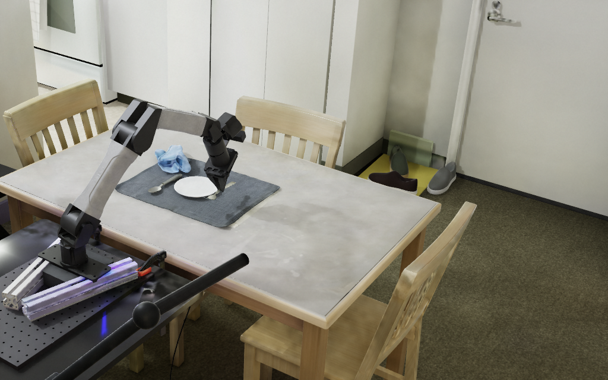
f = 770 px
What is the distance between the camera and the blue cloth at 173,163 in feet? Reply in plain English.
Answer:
Measured from the camera, the blue cloth at 173,163 is 8.4 feet away.
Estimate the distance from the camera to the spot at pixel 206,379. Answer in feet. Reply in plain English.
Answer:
From where the picture was taken, the spot at pixel 206,379 is about 9.1 feet away.
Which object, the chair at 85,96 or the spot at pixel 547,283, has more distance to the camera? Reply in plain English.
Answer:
Between the chair at 85,96 and the spot at pixel 547,283, the more distant from the lens is the spot at pixel 547,283.
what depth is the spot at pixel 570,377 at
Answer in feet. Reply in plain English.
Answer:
The spot at pixel 570,377 has a depth from the camera of 9.6 feet.
